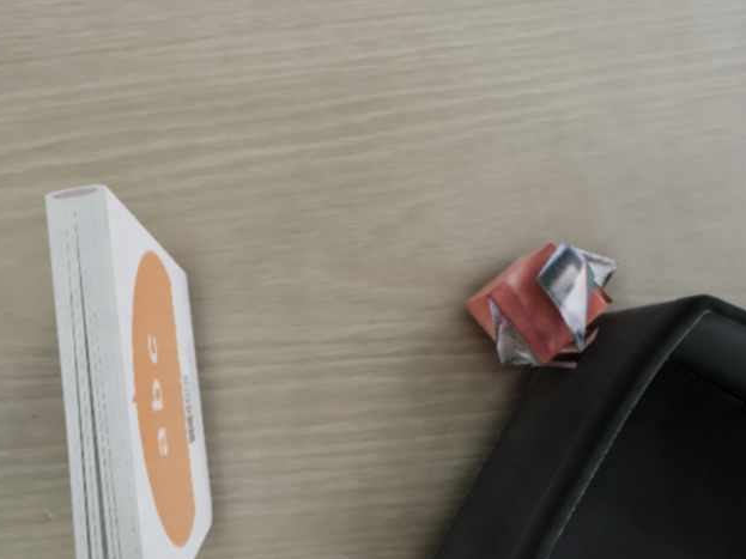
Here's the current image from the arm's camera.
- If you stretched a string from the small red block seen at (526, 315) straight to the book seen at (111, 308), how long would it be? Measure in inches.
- 5.3 in
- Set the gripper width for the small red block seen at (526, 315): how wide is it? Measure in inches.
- 1.9 in
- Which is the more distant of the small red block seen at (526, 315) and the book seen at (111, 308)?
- The small red block
